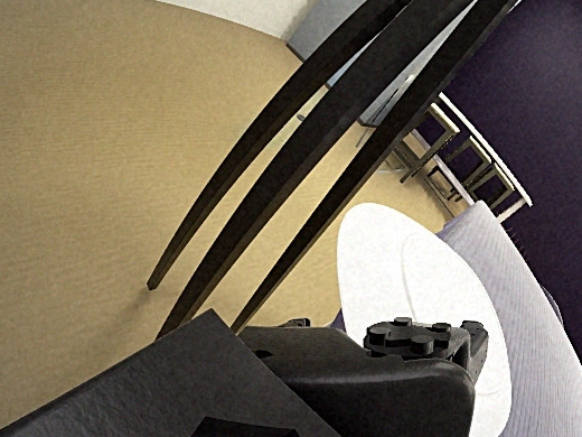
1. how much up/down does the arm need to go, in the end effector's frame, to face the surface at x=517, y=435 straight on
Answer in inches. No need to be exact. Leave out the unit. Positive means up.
-5
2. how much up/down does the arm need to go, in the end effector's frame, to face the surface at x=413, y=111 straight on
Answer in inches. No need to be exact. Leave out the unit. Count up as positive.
7
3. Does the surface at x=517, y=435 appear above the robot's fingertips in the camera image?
no
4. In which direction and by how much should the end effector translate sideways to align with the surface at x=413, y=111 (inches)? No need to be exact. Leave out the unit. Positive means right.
3
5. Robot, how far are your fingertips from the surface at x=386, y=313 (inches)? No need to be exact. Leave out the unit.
1
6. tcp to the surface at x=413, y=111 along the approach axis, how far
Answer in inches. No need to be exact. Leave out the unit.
5
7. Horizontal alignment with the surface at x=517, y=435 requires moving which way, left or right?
right
